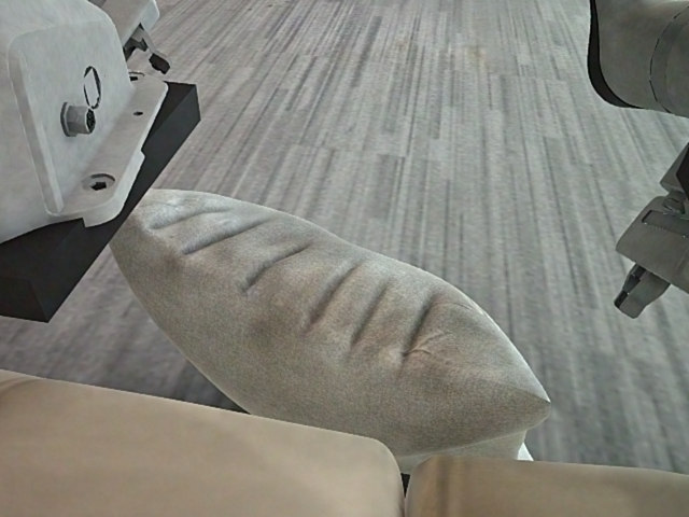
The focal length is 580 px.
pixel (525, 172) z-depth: 1180 millimeters
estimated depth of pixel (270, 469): 266 millimeters
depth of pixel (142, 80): 395 millimeters
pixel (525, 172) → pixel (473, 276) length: 359 millimeters
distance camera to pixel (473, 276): 934 millimeters
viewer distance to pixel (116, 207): 293 millimeters
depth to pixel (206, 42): 1645 millimeters
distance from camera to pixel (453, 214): 1060 millimeters
